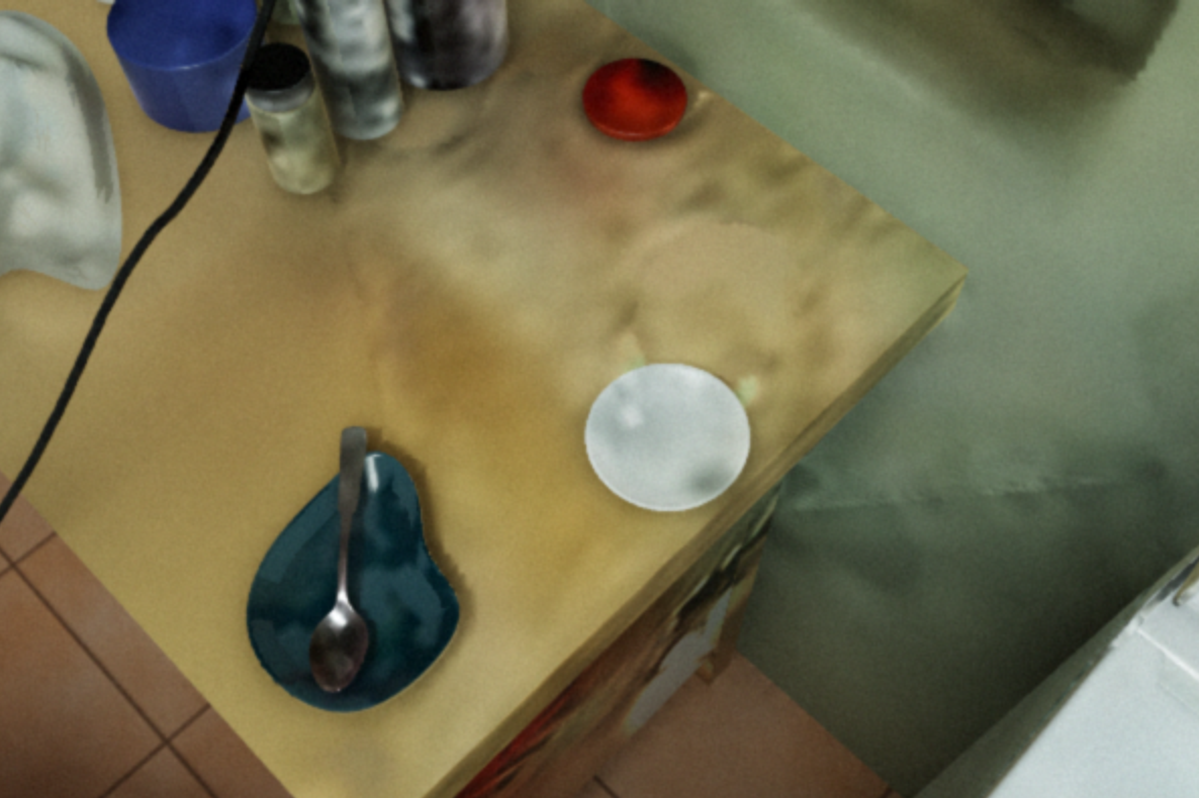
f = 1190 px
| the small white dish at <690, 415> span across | 9.5 cm. |
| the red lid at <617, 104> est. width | 7.3 cm. |
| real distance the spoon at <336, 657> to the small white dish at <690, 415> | 25.0 cm. |
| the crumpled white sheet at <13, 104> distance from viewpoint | 80.2 cm. |
